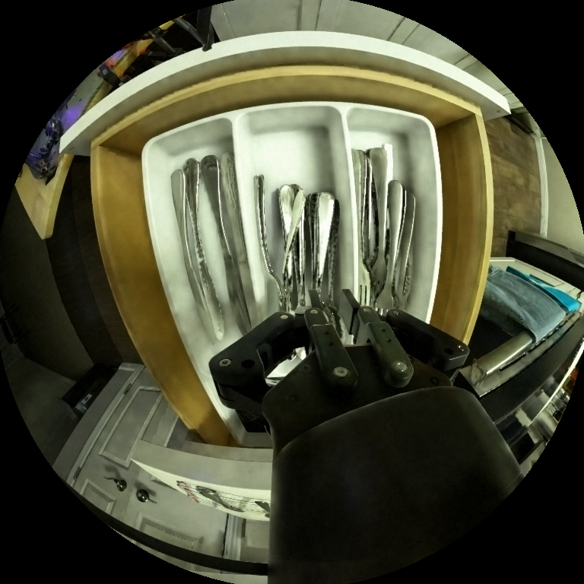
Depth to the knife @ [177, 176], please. Maybe 17.1 centimetres.
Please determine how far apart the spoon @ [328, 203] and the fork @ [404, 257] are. They're about 10.3 centimetres apart.
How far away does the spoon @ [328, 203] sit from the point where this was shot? 18.0 centimetres or so.
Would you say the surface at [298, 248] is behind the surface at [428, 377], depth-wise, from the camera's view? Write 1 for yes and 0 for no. 1
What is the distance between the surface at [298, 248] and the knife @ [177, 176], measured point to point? My estimate is 15.3 centimetres.
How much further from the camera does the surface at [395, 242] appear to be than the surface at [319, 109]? 5.9 centimetres behind.
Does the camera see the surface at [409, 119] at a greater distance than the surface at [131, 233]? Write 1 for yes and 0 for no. 0
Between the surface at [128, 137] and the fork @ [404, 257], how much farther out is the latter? 9.1 centimetres.
